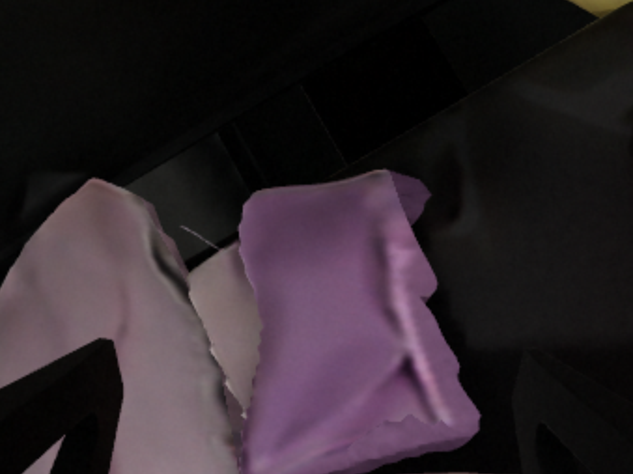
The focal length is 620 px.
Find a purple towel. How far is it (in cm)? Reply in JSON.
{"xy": [365, 286], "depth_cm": 20.3}
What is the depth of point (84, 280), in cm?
22.7
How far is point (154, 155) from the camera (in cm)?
26.2
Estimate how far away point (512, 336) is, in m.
0.23
